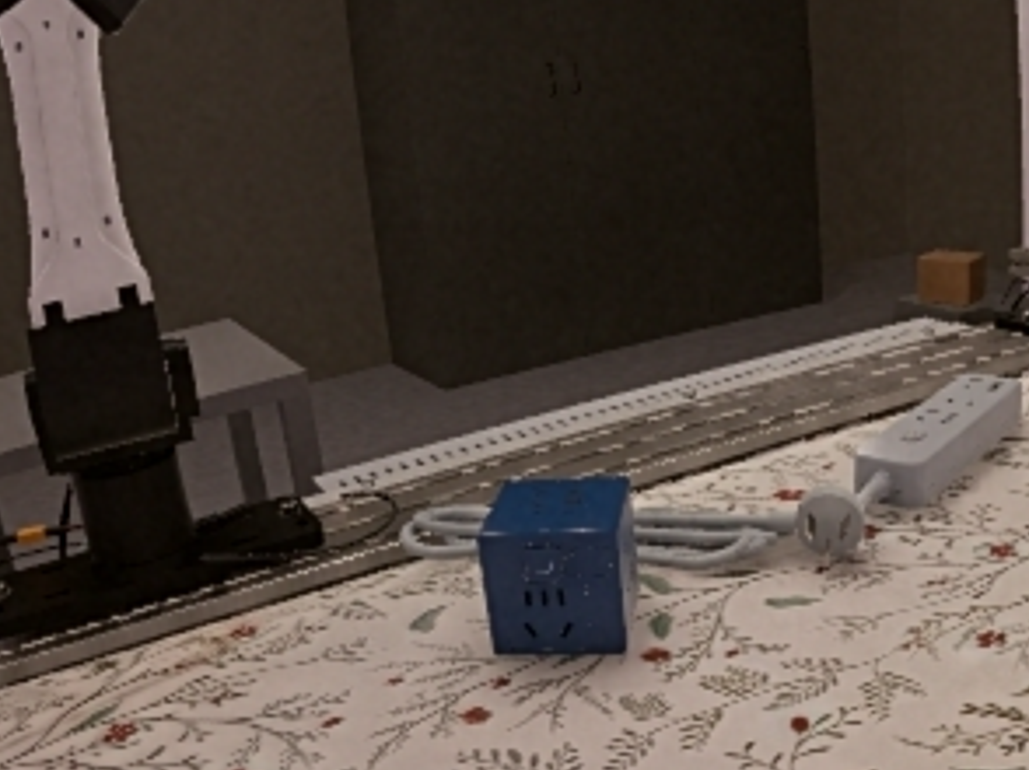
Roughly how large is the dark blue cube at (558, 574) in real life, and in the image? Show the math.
Real span ~ 7.8 cm
Edges: (554, 480), (562, 654)
Span in pixels = sqrt((562 - 554)**2 + (654 - 480)**2) = 174 px
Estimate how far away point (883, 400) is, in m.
0.775
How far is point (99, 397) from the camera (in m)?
0.510
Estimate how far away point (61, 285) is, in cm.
50.0
